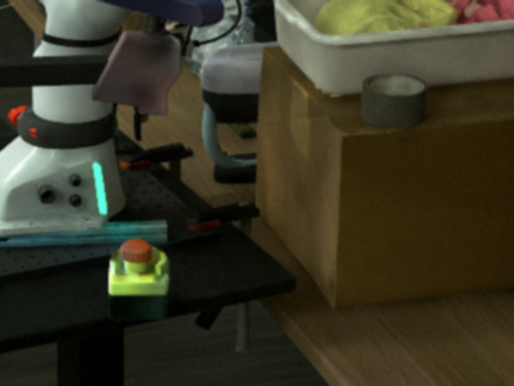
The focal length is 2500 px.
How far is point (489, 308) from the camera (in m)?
3.462
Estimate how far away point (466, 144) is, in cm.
340.4
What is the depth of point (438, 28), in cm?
344.3
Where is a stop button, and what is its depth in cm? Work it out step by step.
Position in the image: (133, 290)
Opposite edges: (139, 240), (139, 320)
Size in pixels = 320 − 240 = 80 px
True size ≈ 10.3 cm
Depth = focal length × true size ÷ size in pixels = 2500 × 10.3 ÷ 80 = 321.9 cm
